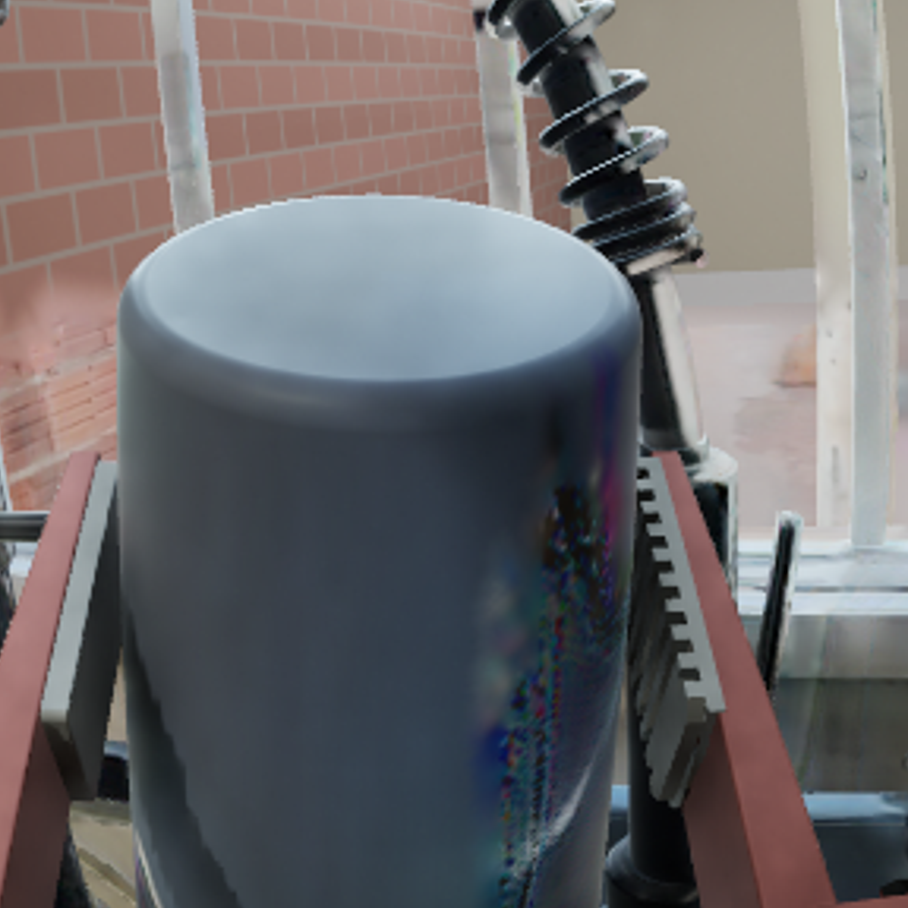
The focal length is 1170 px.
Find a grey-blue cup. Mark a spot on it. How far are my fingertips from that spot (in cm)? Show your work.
Where the fingertips would meet: at (374, 510), depth ≈ 15.5 cm
Grey-blue cup: at (379, 483), depth ≈ 10.7 cm
Ahead = object depth − fingertip depth = 10.7 − 15.5 = -4.8 cm
Right of the fingertips ≈ 0.0 cm
Down from the fingertips ≈ -0.8 cm
Distance = √(ahead² + right² + down²) = √((-4.8)² + 0.0² + (-0.8)²) = 4.9 cm
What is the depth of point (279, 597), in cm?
11.5
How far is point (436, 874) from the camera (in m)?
0.13
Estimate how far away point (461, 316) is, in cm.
11.9
